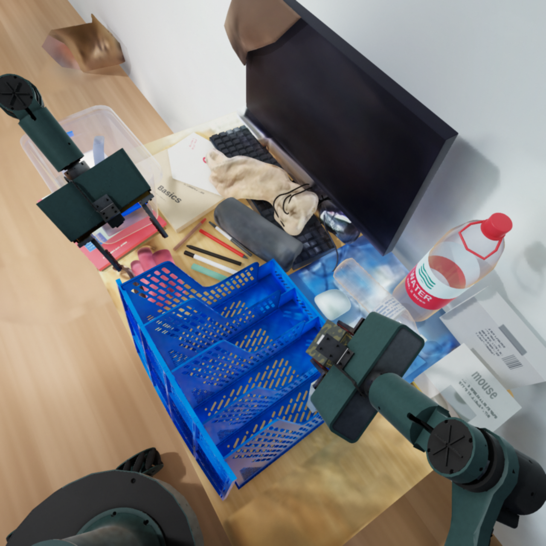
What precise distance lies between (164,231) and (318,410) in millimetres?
389

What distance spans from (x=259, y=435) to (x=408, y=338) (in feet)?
0.72

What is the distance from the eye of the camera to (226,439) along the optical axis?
0.73 m

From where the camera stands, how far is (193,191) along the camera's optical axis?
100.5cm

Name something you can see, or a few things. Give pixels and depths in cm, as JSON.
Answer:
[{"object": "blue plastic container", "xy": [283, 318], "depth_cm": 85.7}, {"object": "blue plastic organizer", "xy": [191, 422], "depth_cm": 55.6}, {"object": "dark grey rounded case", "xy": [242, 219], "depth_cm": 89.3}, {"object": "water bottle", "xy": [441, 284], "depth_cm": 69.6}, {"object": "black computer monitor", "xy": [349, 151], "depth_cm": 77.8}]

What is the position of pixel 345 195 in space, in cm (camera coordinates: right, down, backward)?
(15.6, -16.7, -86.0)

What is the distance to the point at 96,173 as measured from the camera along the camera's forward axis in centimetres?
61.4

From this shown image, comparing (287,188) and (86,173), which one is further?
(287,188)

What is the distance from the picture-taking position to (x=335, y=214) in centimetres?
92.9

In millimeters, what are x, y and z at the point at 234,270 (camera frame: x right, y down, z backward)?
(-86, -5, -901)

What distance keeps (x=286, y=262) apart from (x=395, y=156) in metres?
0.31

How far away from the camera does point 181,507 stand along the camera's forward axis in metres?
1.05

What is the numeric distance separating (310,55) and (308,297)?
47.8 centimetres

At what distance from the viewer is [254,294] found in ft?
2.90

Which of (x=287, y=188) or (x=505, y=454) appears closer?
(x=505, y=454)

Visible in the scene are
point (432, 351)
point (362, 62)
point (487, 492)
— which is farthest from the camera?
point (432, 351)

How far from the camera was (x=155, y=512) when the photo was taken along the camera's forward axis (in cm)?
103.5

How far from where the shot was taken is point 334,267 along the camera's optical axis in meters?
0.92
